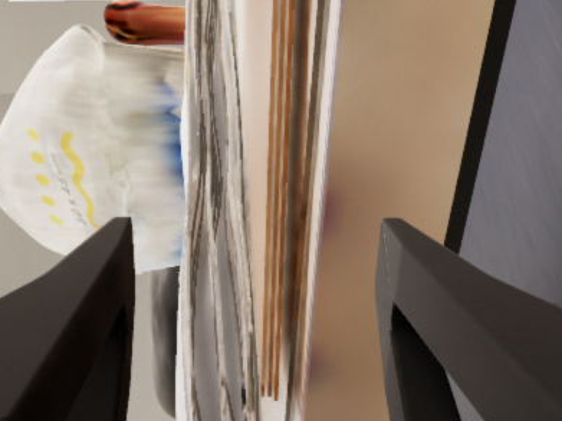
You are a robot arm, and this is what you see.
depth reading for point (191, 118) (cm)	50.5
depth to point (30, 213) (cm)	102.4
point (157, 105) vs point (79, 334) depth delta (cm)	85.8
nearer to lens (point (23, 394) / point (120, 131))	point (23, 394)
